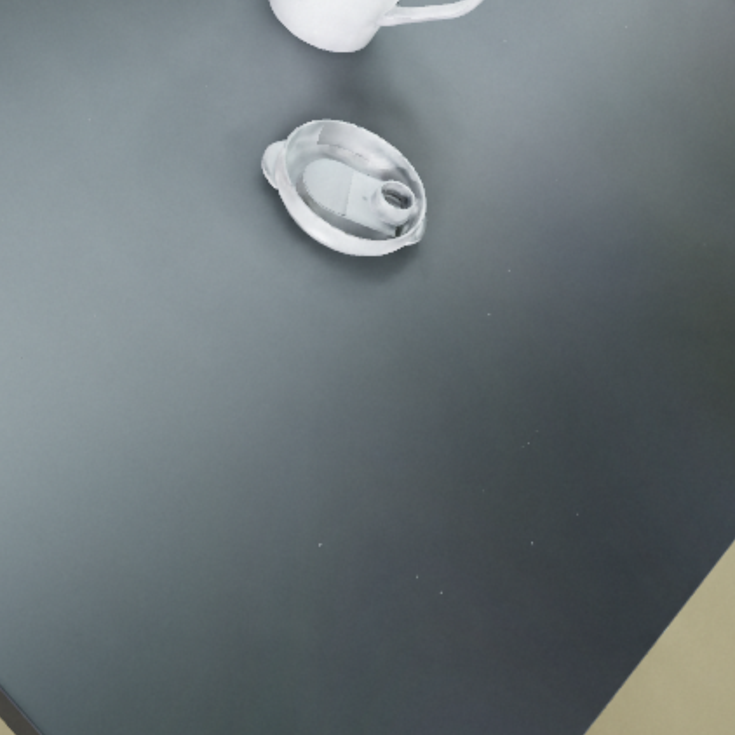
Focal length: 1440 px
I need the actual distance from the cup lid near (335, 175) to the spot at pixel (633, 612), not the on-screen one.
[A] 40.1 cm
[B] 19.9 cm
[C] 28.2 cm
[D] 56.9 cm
[C] 28.2 cm
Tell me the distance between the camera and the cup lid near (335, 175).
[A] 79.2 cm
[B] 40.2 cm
[A] 79.2 cm
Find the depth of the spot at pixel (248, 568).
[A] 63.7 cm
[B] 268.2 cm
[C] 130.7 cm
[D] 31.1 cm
[A] 63.7 cm
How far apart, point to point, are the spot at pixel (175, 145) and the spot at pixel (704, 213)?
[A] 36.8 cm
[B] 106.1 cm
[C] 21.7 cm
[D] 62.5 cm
[A] 36.8 cm
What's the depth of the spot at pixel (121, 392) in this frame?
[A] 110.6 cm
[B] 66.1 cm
[B] 66.1 cm
